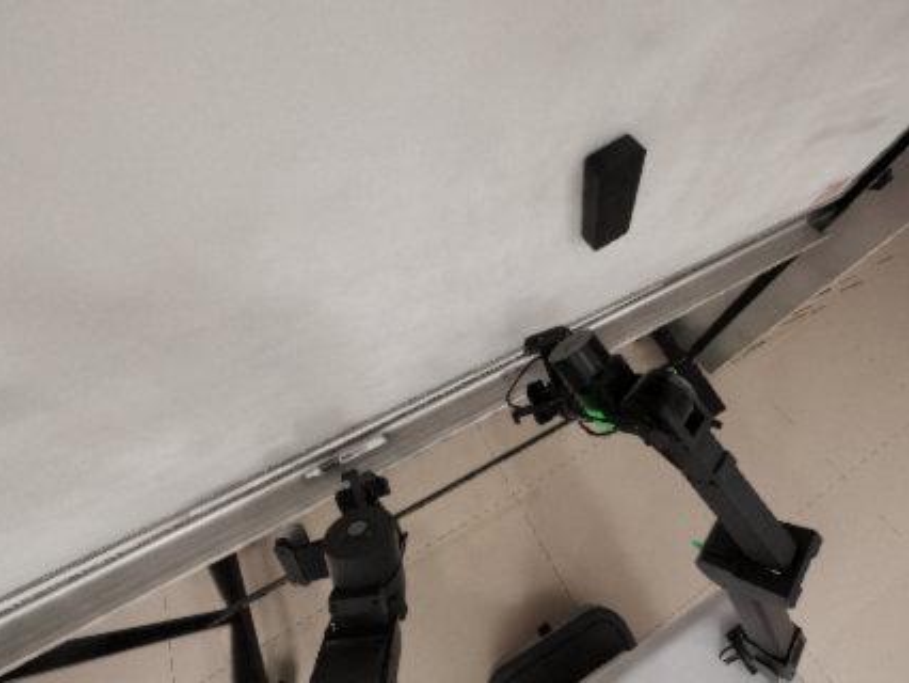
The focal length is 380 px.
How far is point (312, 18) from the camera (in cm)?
18.0
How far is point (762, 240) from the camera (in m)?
0.854
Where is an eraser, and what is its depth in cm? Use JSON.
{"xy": [602, 173], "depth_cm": 33.7}
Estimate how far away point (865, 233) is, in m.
1.040
